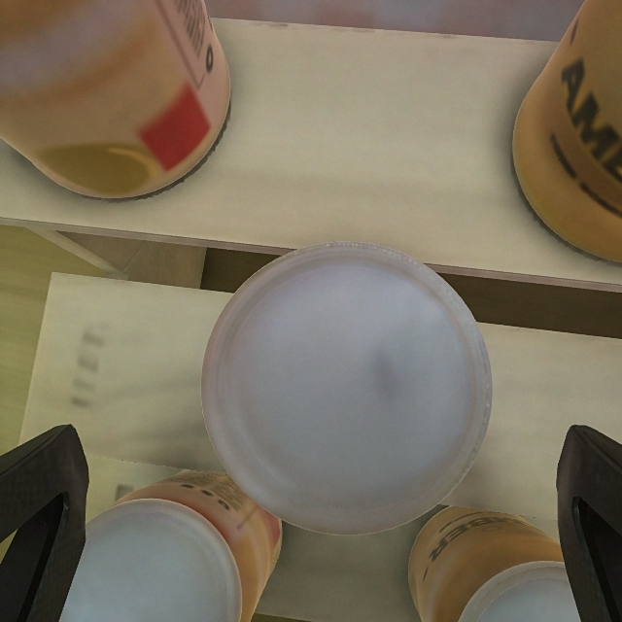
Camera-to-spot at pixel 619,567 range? 8.4 centimetres
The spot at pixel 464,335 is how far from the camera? 10.9 centimetres
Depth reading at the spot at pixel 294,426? 11.0 centimetres
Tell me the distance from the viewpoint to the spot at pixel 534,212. 14.6 centimetres
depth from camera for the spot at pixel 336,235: 14.8 centimetres
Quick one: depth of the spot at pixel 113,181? 14.1 centimetres
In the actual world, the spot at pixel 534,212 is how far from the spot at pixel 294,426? 8.9 centimetres
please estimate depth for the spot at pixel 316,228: 14.9 centimetres
